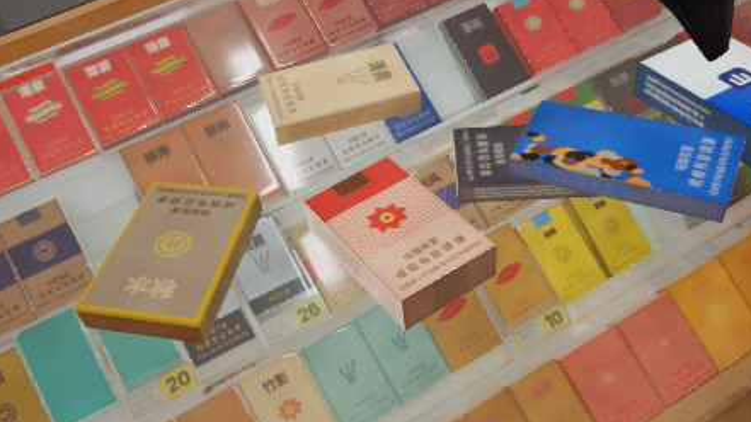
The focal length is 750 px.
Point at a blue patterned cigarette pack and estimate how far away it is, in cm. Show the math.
Pixel: (659, 181)
Edge pixels: (522, 132), (735, 180)
Size in the image = √((735 - 522)² + (180 - 132)²) = 218 px
Actual size ≈ 10.0 cm
Distance = focal length · actual size / size in the image = 750 · 10.0 / 218 = 34.4 cm
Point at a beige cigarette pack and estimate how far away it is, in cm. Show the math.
Pixel: (326, 87)
Edge pixels: (267, 111), (410, 74)
Size in the image = √((410 - 267)² + (111 - 74)²) = 148 px
Actual size ≈ 8.9 cm
Distance = focal length · actual size / size in the image = 750 · 8.9 / 148 = 45.1 cm
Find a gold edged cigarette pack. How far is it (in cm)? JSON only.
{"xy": [181, 230], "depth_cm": 38.5}
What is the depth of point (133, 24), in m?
0.685
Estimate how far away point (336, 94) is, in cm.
44.9
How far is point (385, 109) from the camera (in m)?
0.446
